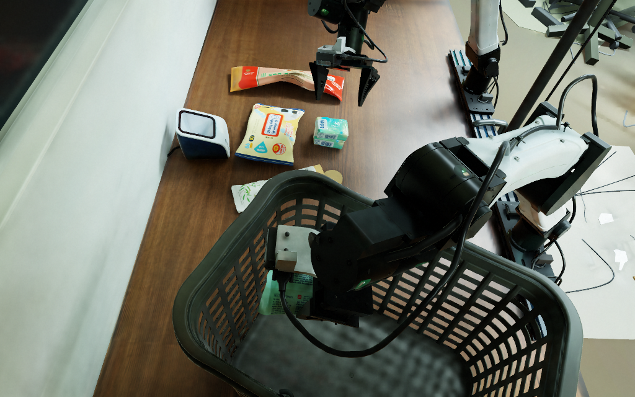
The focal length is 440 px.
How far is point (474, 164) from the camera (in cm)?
40.9
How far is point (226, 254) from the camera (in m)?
0.540
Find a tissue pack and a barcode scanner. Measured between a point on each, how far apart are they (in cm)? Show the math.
Tissue pack: pixel (325, 126), depth: about 101.8 cm
Barcode scanner: pixel (214, 142), depth: about 94.6 cm
Offset in the image plane: about 24.7 cm
Depth offset = 101.8 - 94.6 = 7.2 cm
Straight-line distance = sqrt(offset in the image plane^2 + depth offset^2) = sqrt(24.7^2 + 7.2^2) = 25.7 cm
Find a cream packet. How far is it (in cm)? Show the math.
Position in the image: (269, 144)
Opposite edges: (246, 128), (295, 138)
Size in the image = sqrt((295 - 246)^2 + (138 - 128)^2) = 50 px
Actual size: about 11.7 cm
Distance = focal length * actual size / size in the image = 440 * 11.7 / 50 = 103.0 cm
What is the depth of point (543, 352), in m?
0.783
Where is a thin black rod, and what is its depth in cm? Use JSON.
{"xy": [581, 50], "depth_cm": 80.0}
